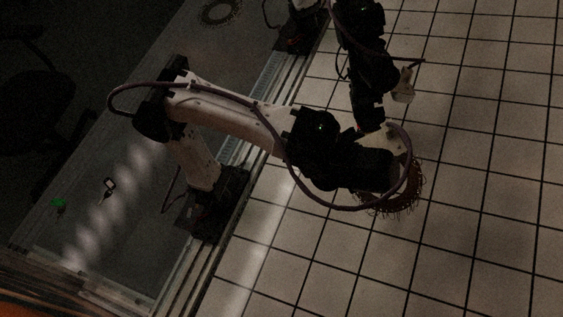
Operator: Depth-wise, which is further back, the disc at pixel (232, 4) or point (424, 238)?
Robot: disc at pixel (232, 4)
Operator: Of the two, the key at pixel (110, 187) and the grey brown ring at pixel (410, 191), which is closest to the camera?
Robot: grey brown ring
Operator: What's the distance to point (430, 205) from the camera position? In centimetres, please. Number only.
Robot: 82.9
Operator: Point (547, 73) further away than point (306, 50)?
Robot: no
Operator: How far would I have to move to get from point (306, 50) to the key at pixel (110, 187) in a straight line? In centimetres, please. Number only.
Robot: 67.8
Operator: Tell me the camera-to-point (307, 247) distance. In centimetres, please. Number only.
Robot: 84.4
